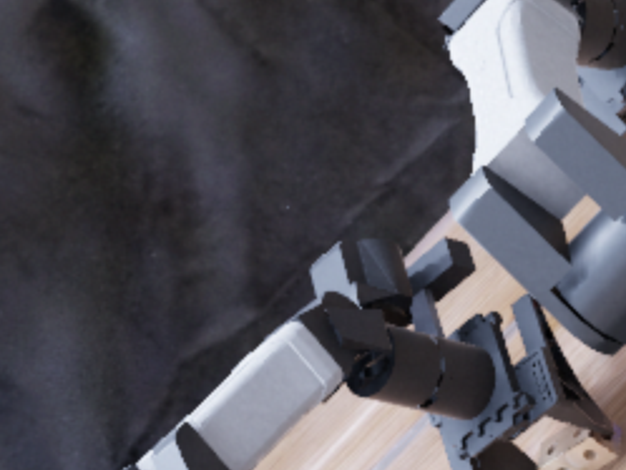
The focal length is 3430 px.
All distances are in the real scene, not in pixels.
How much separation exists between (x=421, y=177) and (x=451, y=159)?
3.2 cm

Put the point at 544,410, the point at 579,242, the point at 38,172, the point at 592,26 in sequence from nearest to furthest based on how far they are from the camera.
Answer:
1. the point at 579,242
2. the point at 592,26
3. the point at 544,410
4. the point at 38,172

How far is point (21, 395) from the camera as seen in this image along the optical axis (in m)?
3.231

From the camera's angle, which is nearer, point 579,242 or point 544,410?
point 579,242

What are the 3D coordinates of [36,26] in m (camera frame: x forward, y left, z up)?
(3.034, 0.243, 0.184)

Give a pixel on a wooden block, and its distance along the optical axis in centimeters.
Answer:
(569, 468), 261.4 centimeters

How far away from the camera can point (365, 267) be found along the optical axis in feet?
8.317

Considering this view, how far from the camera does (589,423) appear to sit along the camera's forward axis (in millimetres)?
2567

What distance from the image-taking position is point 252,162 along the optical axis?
3.106 m

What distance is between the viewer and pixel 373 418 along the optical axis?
300.0cm

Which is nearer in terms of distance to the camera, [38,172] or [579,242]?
[579,242]

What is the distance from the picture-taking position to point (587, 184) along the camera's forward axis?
73.07 inches

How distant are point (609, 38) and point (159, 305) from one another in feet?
3.588

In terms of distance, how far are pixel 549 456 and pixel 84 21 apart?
0.667 m

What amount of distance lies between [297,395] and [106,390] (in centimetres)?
85.4

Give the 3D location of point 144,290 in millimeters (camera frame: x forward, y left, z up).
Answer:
(3174, 155, -51)

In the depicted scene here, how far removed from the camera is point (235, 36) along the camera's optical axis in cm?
304.4

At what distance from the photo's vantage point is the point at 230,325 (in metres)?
3.196
